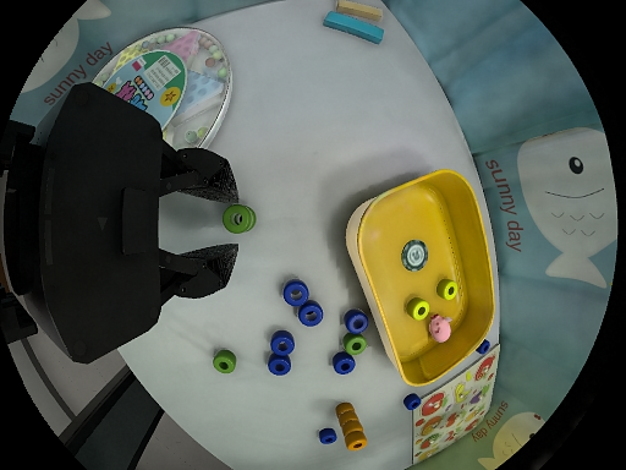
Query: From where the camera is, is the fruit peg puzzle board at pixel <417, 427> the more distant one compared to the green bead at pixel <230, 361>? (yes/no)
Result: yes
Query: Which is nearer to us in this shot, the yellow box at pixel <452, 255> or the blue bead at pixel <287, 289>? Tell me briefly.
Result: It's the blue bead.
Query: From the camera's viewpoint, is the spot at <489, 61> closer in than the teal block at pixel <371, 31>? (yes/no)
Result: yes
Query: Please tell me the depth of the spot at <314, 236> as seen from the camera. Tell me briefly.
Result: 249 millimeters, roughly.
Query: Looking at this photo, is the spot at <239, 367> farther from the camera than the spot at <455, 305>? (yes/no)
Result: no
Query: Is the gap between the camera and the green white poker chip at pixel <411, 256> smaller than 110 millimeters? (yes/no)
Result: no
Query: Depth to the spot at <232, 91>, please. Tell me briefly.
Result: I'd estimate 226 millimeters.
